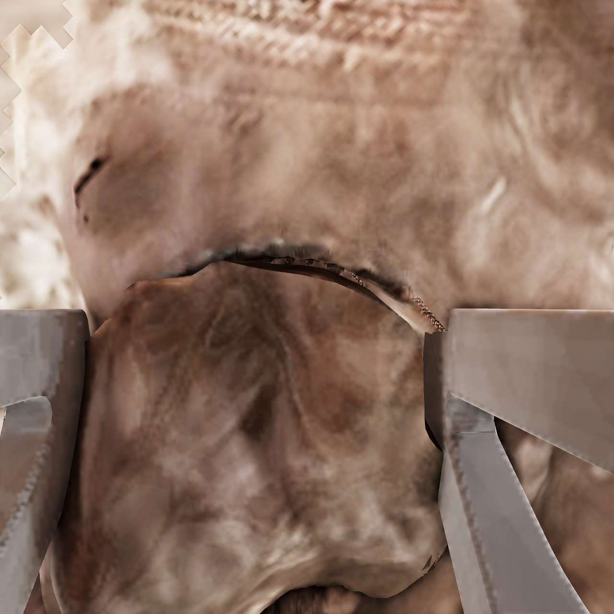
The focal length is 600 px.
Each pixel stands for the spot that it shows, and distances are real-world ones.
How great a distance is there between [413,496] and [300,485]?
1.4 cm

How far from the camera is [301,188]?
0.065m

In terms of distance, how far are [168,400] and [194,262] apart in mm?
19

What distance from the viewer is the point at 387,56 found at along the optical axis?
0.217 ft

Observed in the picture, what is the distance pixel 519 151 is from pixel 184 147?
0.040 m

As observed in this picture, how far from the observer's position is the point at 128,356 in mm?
71

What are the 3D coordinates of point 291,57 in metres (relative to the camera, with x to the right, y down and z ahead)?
(-0.002, -0.028, 0.067)

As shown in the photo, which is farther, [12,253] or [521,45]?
[12,253]

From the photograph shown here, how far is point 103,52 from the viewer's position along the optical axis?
0.279 ft

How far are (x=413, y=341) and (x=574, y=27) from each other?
4.4 centimetres

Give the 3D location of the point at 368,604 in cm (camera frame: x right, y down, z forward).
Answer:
(0.9, 4.3, 8.6)

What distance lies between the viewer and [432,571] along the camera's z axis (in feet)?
0.281

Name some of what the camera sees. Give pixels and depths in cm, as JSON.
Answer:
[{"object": "soil clod", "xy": [305, 414], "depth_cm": 7.3}]

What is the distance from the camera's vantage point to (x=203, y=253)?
0.076m

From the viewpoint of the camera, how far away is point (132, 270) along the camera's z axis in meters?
0.076

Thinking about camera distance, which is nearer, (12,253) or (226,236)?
(226,236)

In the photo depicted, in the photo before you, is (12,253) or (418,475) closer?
(418,475)

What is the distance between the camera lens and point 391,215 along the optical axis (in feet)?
0.210
